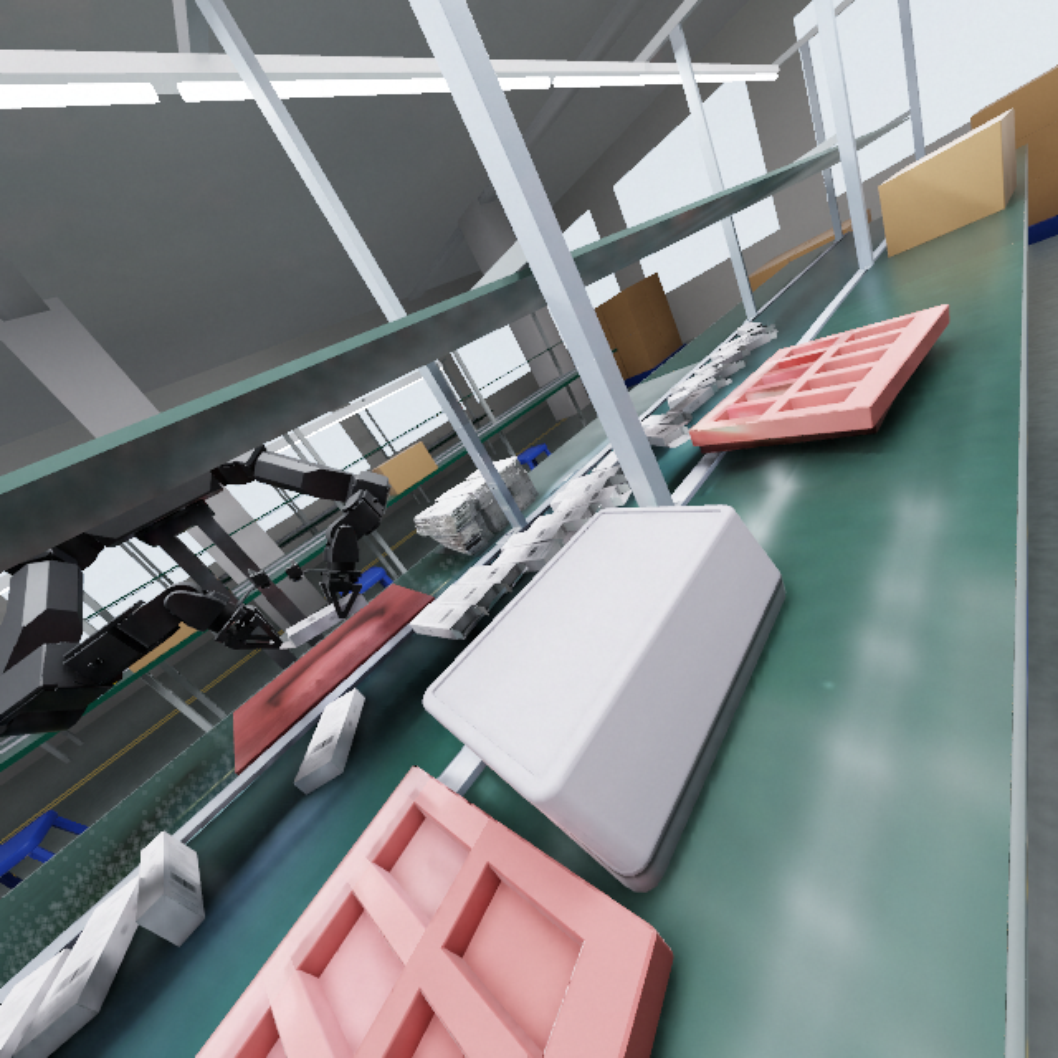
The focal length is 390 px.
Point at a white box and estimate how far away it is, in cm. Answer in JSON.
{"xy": [48, 1025], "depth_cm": 41.1}
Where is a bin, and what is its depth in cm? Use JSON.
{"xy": [557, 711], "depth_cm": 31.4}
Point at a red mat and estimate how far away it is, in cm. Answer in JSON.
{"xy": [369, 632], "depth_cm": 94.0}
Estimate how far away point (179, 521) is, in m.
1.04
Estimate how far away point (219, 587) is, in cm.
108.8
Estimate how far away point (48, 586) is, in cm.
76.7
